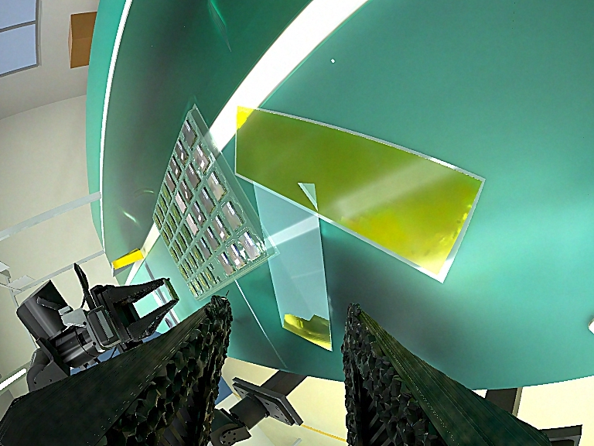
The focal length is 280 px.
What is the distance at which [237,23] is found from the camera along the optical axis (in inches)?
8.54

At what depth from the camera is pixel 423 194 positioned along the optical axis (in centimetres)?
16.4

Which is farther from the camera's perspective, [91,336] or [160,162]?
[160,162]

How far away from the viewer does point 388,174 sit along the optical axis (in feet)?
0.58

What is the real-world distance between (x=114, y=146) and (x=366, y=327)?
855 millimetres

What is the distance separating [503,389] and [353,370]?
31.7cm

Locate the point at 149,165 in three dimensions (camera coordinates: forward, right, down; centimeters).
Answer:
(48.4, -29.1, -11.4)

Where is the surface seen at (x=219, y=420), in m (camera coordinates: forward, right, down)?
(0.417, -0.147, 0.375)

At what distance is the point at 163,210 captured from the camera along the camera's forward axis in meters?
0.47

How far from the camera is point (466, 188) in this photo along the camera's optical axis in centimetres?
14.3

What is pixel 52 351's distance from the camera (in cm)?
24.4

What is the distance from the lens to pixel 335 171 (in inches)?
8.04

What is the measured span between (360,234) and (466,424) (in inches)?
7.13

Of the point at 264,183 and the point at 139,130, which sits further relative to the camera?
the point at 139,130

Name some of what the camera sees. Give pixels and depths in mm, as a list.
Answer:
- clear plastic module tray (216, 271): 403 mm
- clear plastic strip (289, 274): 288 mm
- silver module (252, 252): 305 mm

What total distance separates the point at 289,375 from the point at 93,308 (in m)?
0.45

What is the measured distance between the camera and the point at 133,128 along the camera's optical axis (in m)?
0.50
